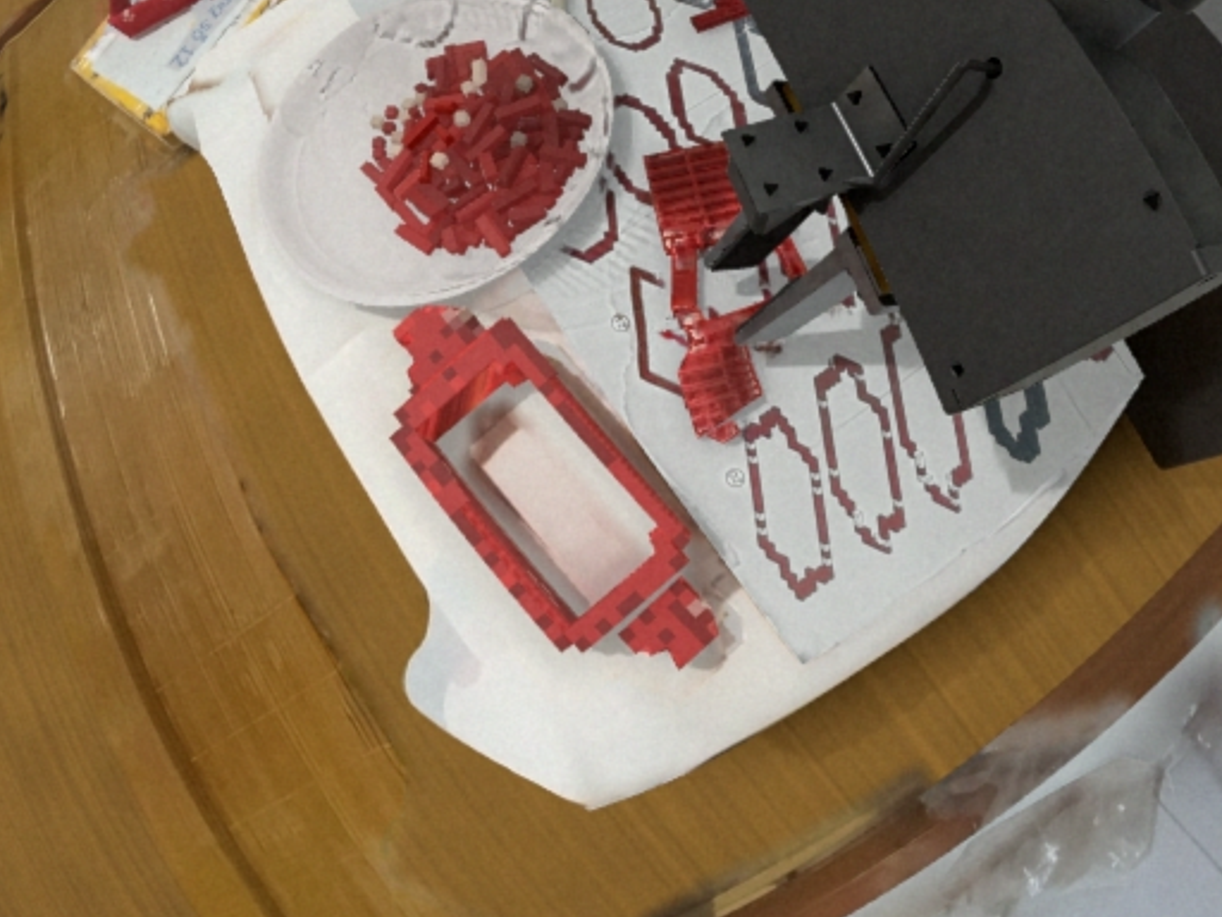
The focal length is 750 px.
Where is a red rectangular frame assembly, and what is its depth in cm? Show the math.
Pixel: (447, 357)
Edge pixels: (451, 521), (584, 410)
Apparent size = √((584 − 451)² + (521 − 410)²) = 173 px
True size ≈ 6.5 cm
Distance = focal length × true size ÷ apparent size = 750 × 6.5 ÷ 173 = 28.2 cm
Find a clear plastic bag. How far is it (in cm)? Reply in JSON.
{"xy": [1099, 837], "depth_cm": 70.5}
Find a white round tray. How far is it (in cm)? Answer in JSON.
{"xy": [335, 244], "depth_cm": 32.6}
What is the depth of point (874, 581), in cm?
27.8
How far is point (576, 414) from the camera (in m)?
0.275
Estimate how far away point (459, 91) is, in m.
0.340
